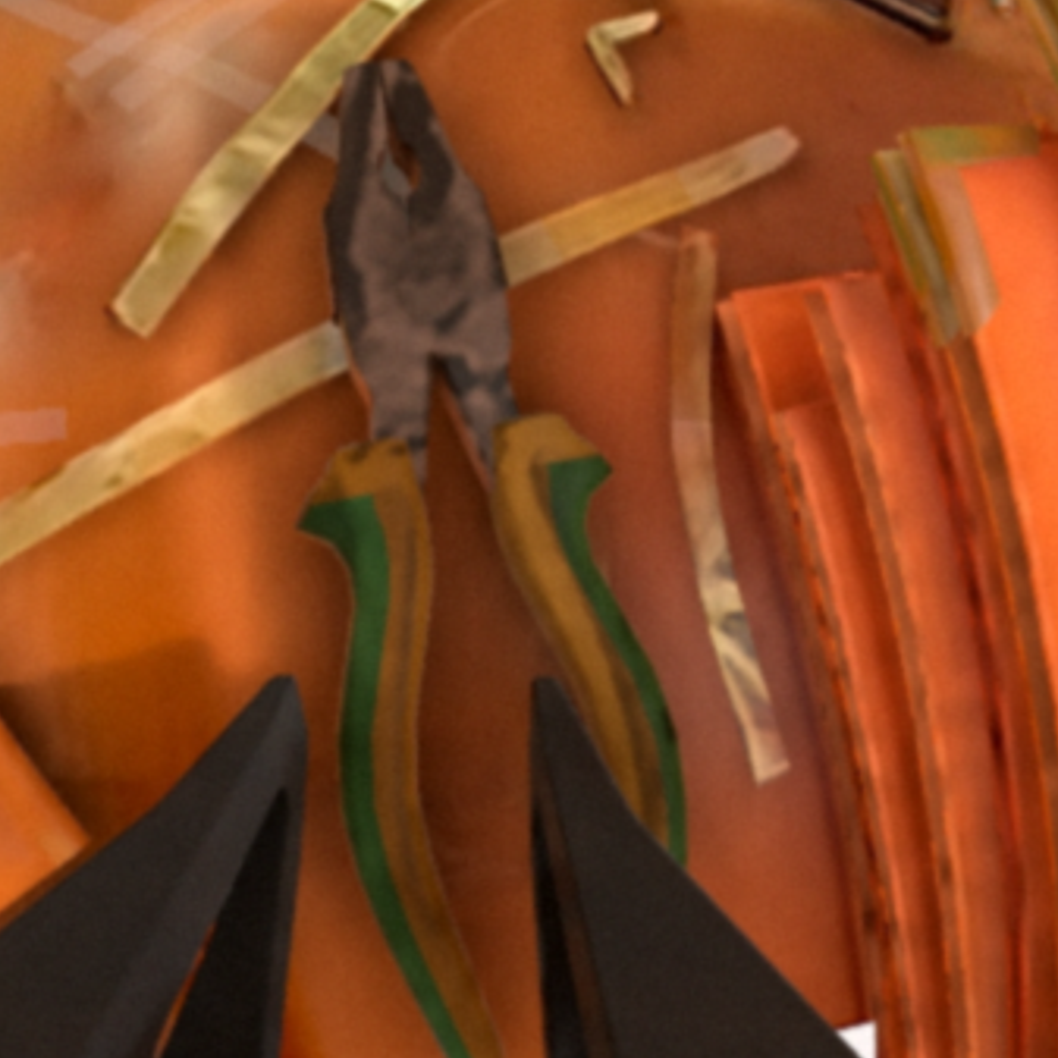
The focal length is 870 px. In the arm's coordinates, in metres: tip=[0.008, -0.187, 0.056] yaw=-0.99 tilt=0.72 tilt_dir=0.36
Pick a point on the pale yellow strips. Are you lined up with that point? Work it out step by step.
Pale yellow strips: at (302, 89)
Going straight down, the gripper lands at: (407, 697)
Gap right in the picture ≈ -0.019 m
Gap up in the picture ≈ 0.107 m
Picture right, in the arm's axes = (cos(yaw), sin(yaw)) = (cos(-0.99), sin(-0.99)) = (0.549, -0.836)
Picture up, in the arm's axes = (-sin(yaw), cos(yaw)) = (0.836, 0.549)
Move = gap right * picture right + gap up * picture up = -0.019 * (0.549, -0.836) + 0.107 * (0.836, 0.549) = (0.079, 0.075) m
Goal = tip + move = (0.008, -0.187) + (0.079, 0.075) = (0.087, -0.112) m
Distance to move = sqrt(0.079^2 + 0.075^2) = 0.109 m
Lined up (within 0.02 m)? 0.109 >= 0.02, so no
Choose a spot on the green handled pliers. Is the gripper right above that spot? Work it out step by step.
Green handled pliers: at (425, 243)
Going straight down, the gripper lands at: (407, 697)
Gap right in the picture ≈ 0.003 m
Gap up in the picture ≈ 0.071 m
Picture right, in the arm's axes = (cos(yaw), sin(yaw)) = (cos(-0.99), sin(-0.99)) = (0.549, -0.836)
Picture up, in the arm's axes = (-sin(yaw), cos(yaw)) = (0.836, 0.549)
Move = gap right * picture right + gap up * picture up = 0.003 * (0.549, -0.836) + 0.071 * (0.836, 0.549) = (0.061, 0.036) m
Goal = tip + move = (0.008, -0.187) + (0.061, 0.036) = (0.069, -0.151) m
Distance to move = sqrt(0.061^2 + 0.036^2) = 0.071 m
Lined up (within 0.02 m)? 0.071 >= 0.02, so no
